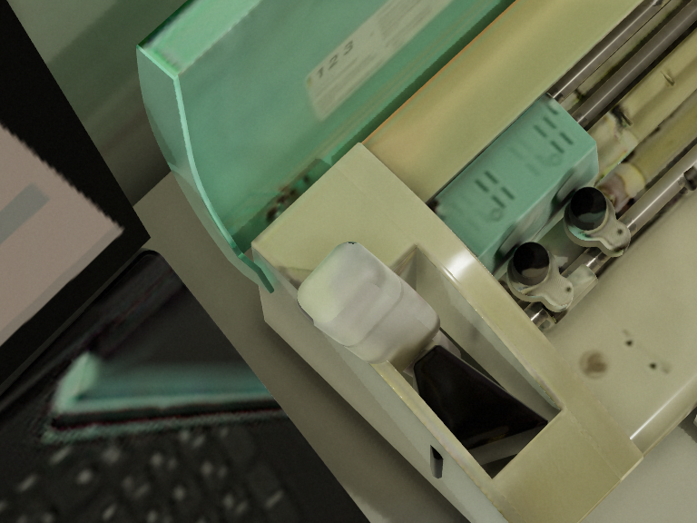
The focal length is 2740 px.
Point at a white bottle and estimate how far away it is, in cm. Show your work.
Pixel: (378, 328)
Endpoints: (353, 353), (410, 286)
Apparent size = sqrt((410 - 353)**2 + (353 - 286)**2) = 88 px
True size ~ 3.8 cm
Depth = focal length * true size / apparent size = 2740 * 3.8 / 88 = 118.3 cm
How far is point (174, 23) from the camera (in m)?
1.094
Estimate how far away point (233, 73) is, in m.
1.206
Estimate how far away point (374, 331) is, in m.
1.189
